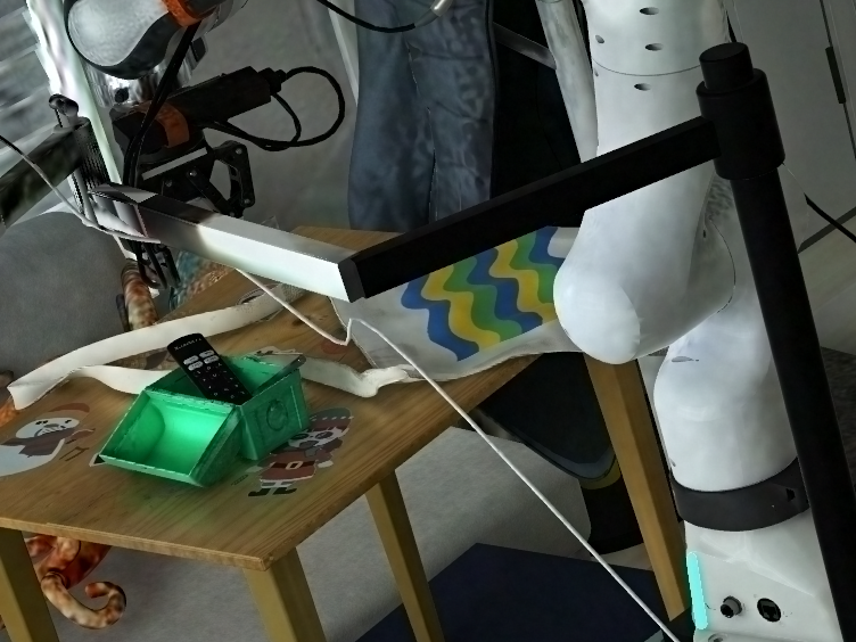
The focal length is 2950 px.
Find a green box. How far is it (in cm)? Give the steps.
Location: (180, 446)
Edges: (117, 426), (305, 428)
Apparent size = √((305 - 117)² + (428 - 426)²) = 188 px
Actual size ≈ 17.6 cm
Depth = focal length · actual size / apparent size = 2950 · 17.6 / 188 = 276.2 cm
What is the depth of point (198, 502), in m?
2.639
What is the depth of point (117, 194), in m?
2.014
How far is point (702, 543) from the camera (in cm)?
248.7
